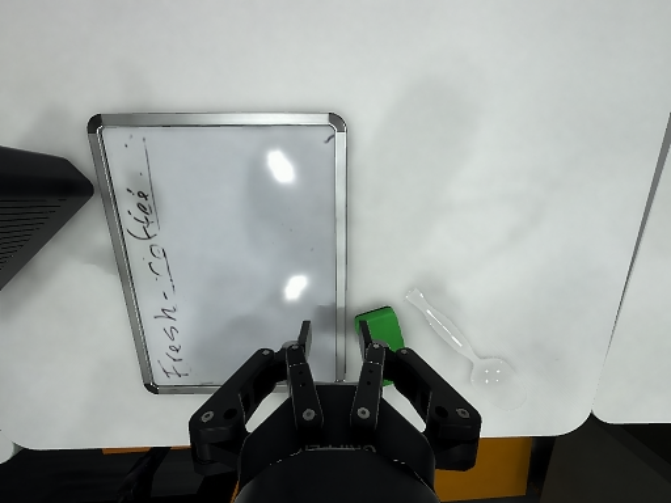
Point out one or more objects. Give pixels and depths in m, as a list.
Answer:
- clear spoon (496, 391): 0.306 m

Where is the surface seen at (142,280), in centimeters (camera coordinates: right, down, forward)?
(-24.4, 3.7, 27.2)

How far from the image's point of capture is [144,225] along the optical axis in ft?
0.848

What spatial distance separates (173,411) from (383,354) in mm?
375

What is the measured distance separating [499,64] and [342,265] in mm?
284

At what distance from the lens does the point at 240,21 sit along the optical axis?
227mm

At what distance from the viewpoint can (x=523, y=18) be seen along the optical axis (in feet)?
0.754

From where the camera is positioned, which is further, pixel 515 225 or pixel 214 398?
pixel 515 225

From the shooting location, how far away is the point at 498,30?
23.2cm

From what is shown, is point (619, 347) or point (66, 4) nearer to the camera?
point (66, 4)

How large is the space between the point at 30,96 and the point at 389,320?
1.598 ft

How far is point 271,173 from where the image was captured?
24.8cm

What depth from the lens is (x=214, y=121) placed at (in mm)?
232

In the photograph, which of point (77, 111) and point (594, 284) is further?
point (594, 284)

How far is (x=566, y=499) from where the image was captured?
101.5 cm

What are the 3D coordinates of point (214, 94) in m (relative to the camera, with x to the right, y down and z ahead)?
(-0.136, -0.175, 0.241)

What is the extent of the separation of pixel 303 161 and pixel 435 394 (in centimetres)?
23.9

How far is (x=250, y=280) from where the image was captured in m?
0.274
